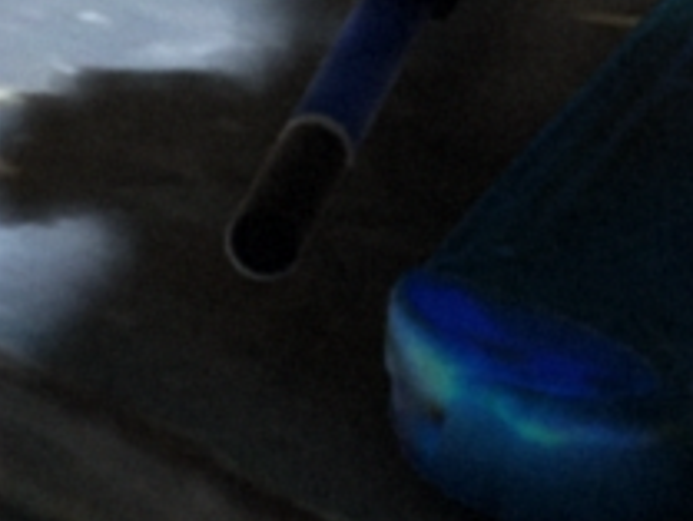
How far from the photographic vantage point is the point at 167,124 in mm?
619

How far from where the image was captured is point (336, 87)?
582mm

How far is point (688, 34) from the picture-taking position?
61.8 cm

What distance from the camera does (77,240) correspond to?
0.589 m

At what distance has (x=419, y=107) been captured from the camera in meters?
0.631

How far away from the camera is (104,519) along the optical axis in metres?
0.556

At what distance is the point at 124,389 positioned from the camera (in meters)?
0.558

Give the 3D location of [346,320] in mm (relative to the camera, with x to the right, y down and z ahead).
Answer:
(0, 6, 578)

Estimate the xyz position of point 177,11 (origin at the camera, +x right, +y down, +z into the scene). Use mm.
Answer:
(-19, -28, 649)

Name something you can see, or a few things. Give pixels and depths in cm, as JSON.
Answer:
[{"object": "blue writing utensil", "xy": [339, 84], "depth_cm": 58.3}]

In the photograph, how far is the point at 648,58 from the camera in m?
0.610
